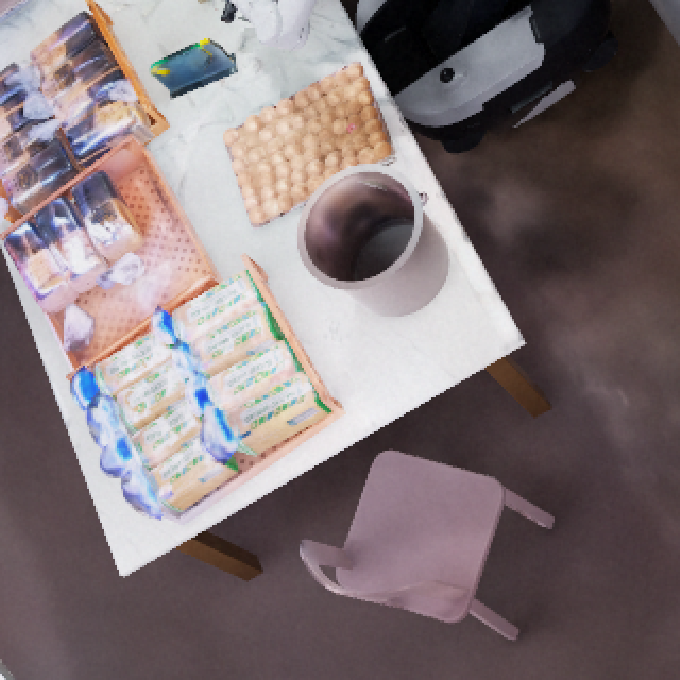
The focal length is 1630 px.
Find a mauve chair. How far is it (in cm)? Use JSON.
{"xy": [426, 545], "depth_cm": 420.9}
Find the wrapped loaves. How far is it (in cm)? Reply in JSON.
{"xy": [181, 470], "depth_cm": 414.9}
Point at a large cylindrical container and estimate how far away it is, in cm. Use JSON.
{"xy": [396, 239], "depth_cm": 423.3}
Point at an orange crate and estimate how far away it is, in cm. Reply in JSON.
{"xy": [164, 283], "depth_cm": 449.5}
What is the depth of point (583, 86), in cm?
493.3
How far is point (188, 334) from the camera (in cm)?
427.9
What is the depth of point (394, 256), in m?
4.218
